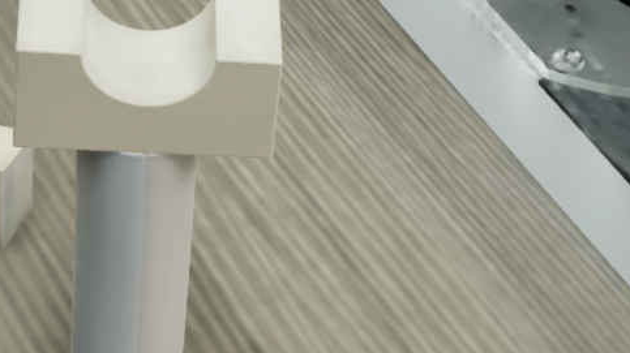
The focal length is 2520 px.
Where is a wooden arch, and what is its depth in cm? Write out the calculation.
Pixel: (140, 87)
Opposite edges: (15, 69), (280, 79)
Apparent size = √((280 − 15)² + (79 − 69)²) = 265 px
Actual size ≈ 6.1 cm
Distance = focal length × actual size / apparent size = 2520 × 6.1 / 265 = 58.0 cm
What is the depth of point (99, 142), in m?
0.597
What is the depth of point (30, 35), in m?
0.582
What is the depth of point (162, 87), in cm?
59.4
